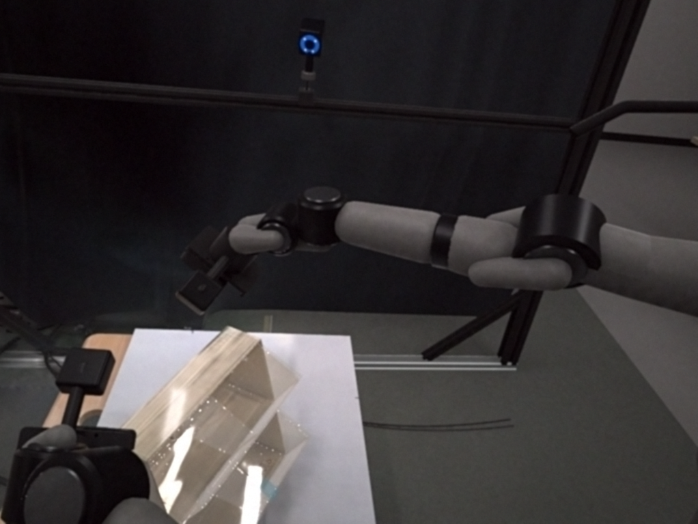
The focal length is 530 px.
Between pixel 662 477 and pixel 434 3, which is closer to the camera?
pixel 434 3

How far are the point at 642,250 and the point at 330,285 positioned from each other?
6.111 ft

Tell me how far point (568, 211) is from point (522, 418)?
1.692 metres

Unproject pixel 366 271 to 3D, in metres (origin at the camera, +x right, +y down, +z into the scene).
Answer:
(0.076, 0.042, 2.314)

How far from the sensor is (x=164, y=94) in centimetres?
151.3

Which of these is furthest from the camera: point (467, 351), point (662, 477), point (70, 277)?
point (467, 351)

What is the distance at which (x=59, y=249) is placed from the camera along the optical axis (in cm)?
196.9

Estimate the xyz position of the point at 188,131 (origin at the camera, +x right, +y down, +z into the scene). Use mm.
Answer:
(-548, -446, 1818)

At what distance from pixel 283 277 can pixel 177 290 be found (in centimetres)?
43.9

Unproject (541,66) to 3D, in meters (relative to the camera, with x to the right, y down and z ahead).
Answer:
(0.639, -0.650, 1.766)

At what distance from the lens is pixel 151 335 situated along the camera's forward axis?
120.0cm

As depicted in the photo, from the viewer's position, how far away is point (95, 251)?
79.98 inches

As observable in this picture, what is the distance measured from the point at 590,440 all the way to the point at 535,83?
4.285 ft

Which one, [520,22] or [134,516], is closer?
[134,516]

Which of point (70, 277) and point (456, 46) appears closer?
point (456, 46)

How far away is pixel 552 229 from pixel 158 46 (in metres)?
1.504

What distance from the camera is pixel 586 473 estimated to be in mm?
1847

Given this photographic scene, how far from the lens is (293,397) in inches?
42.95

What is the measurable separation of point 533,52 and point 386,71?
0.484m

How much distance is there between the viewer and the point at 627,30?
5.100ft

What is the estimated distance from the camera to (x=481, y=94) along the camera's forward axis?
1.800m

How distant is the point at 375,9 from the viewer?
1.656 metres

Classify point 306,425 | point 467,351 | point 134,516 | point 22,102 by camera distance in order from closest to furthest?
point 134,516 < point 306,425 < point 22,102 < point 467,351
